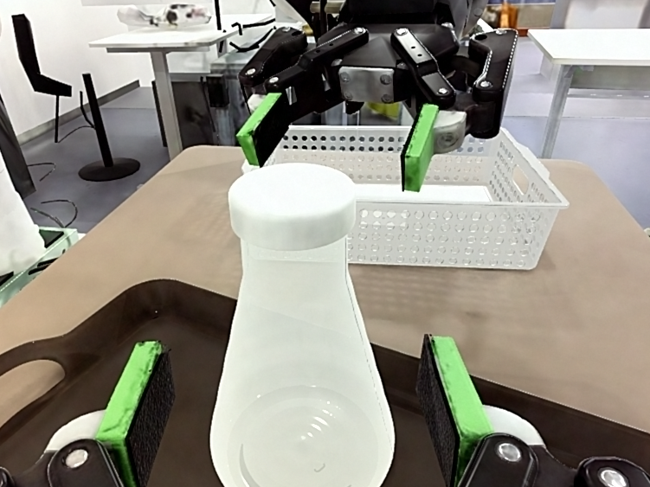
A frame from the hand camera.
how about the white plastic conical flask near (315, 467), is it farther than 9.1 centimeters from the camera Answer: Yes
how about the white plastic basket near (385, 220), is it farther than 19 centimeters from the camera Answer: Yes
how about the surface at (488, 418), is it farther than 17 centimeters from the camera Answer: No
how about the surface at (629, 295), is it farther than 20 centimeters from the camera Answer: Yes
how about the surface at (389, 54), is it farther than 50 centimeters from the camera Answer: No
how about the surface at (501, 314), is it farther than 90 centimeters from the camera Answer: No
